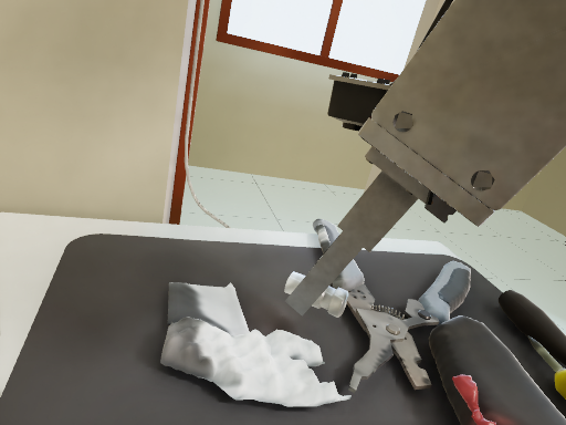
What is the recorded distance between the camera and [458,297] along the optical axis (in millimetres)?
295

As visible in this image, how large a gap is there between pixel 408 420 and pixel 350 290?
98 mm

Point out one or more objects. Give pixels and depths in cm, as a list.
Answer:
- crumpled white tissue (222,350): 19.5 cm
- yellow small screwdriver (561,384): 23.6 cm
- grey handled wire stripper (437,308): 27.5 cm

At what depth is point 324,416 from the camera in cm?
18.9

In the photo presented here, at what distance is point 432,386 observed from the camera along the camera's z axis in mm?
224

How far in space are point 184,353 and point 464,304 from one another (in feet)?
0.756

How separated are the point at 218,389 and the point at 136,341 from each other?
1.99 inches

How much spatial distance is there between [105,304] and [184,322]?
5.3 centimetres

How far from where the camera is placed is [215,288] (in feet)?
0.822

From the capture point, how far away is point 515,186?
101 millimetres

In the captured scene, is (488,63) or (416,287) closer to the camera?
(488,63)

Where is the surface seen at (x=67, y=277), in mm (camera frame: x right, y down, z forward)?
(-129, 39, 240)

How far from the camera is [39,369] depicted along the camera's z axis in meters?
0.178

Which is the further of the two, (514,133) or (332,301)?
(332,301)

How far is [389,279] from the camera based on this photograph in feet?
1.071

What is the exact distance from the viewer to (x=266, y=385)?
0.183m

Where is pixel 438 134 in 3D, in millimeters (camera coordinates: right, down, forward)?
(41, -21, 105)

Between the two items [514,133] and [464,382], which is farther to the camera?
[464,382]
